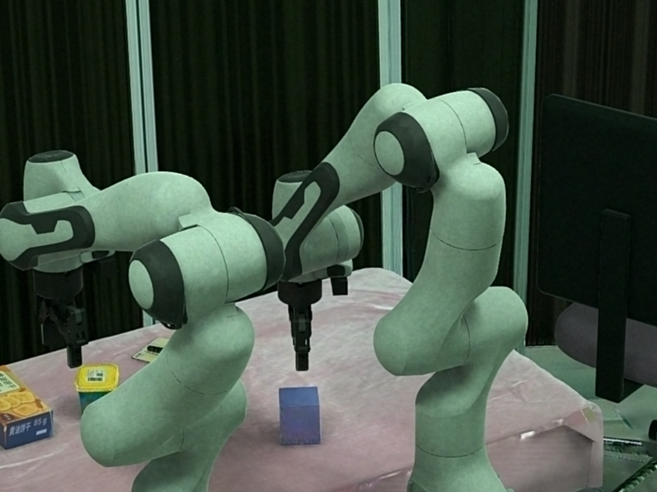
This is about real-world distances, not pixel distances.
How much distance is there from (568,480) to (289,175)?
795 millimetres

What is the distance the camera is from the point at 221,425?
336.8 cm

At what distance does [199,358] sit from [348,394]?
3.489ft

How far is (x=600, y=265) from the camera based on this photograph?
4.697 meters

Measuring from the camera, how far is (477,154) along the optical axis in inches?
136.82

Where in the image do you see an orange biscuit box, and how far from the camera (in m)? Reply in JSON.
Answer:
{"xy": [7, 419], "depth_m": 3.988}

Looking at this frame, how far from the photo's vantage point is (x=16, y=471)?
3932 millimetres

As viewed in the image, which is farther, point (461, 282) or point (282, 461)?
point (282, 461)

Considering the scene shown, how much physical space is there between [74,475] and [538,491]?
82.5 centimetres

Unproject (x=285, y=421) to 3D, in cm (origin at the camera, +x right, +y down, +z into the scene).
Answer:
(-7.3, 29.9, 398.3)

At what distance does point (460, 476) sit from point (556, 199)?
3.955 feet

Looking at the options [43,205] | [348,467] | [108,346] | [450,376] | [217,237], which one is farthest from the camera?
[108,346]

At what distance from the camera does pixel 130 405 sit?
3279 mm

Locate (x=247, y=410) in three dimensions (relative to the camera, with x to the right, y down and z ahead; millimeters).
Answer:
(-142, 291, 4118)

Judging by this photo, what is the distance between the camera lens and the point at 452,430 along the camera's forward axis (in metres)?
3.623

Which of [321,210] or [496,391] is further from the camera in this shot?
[496,391]

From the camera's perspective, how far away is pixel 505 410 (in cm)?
410.7

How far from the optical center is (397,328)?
3.532 m

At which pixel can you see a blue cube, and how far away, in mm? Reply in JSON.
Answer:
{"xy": [297, 432], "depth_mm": 3993}
